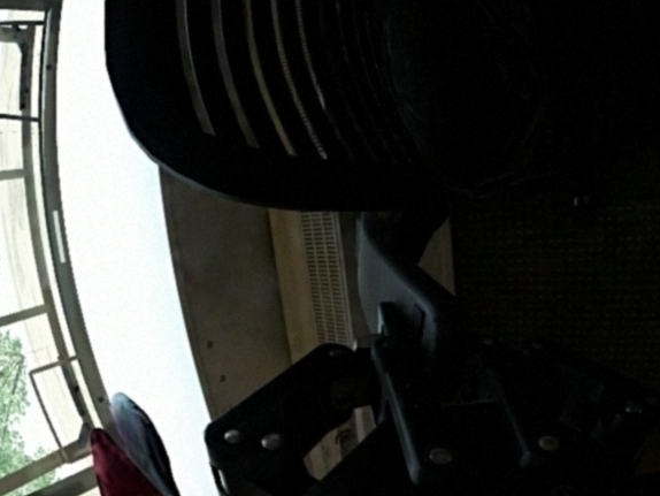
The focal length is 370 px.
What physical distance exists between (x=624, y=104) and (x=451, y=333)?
42.5 centimetres

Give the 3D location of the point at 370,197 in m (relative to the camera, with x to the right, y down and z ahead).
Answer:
(0.030, -0.037, 0.264)

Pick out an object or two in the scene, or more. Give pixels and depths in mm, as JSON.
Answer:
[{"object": "black chair", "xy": [155, 75], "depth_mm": 193}]

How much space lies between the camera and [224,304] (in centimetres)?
45.0

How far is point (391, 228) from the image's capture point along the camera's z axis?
0.914ft

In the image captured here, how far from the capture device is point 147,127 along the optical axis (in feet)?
0.60

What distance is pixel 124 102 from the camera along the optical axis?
181mm

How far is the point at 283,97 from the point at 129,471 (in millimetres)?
677

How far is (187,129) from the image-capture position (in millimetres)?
198

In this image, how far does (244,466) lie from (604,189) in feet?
1.53

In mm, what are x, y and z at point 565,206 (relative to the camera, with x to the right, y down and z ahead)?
(549, -93, 736)

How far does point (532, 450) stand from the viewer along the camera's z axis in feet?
0.20

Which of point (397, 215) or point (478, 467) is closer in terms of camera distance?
point (478, 467)

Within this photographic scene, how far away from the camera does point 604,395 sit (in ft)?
0.28

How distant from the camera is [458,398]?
989 millimetres

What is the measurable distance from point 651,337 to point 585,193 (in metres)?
0.62

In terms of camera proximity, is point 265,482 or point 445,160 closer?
point 265,482

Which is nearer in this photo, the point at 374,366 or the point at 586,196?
the point at 374,366
